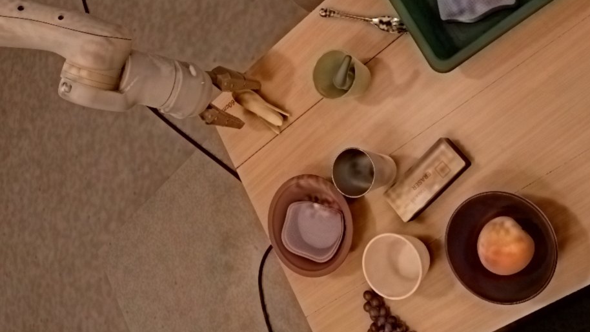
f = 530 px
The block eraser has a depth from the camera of 79 cm.
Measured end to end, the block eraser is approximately 13 cm.
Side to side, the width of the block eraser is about 6 cm.
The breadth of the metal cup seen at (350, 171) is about 7 cm.
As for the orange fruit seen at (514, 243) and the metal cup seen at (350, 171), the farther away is the metal cup.
